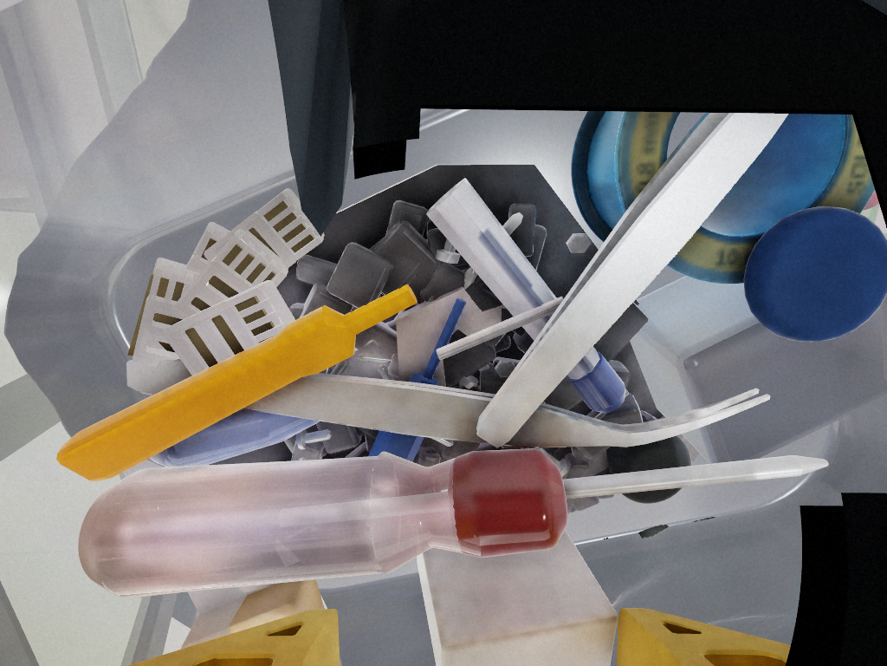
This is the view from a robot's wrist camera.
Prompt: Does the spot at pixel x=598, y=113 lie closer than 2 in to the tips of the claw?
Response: No

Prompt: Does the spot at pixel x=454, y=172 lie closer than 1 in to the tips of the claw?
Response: No

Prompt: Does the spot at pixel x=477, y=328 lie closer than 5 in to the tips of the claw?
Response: Yes

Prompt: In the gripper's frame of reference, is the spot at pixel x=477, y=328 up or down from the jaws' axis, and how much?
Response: Up by 2.2 in

